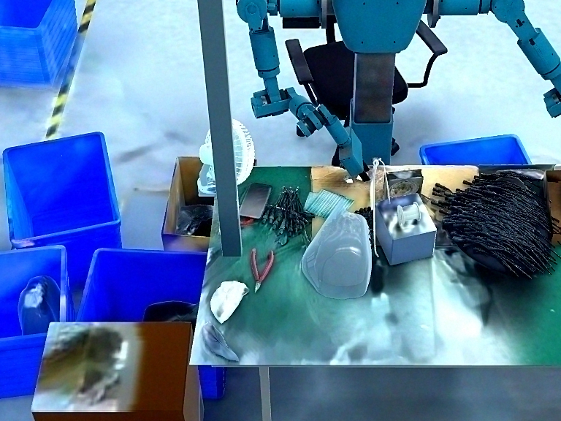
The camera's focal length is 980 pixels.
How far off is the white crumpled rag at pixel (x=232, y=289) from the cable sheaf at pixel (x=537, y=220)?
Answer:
around 0.96 metres
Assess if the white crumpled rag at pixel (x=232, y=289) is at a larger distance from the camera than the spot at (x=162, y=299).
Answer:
no
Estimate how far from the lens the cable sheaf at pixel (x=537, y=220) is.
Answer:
around 3.03 metres
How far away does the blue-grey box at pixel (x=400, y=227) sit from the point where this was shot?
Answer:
around 2.93 metres
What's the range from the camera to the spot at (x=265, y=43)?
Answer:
around 3.16 metres
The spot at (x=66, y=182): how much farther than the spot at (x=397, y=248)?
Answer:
around 1.22 metres
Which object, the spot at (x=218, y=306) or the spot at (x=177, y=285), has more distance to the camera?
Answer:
the spot at (x=177, y=285)
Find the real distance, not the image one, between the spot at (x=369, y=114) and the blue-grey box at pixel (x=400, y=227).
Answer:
around 0.54 metres
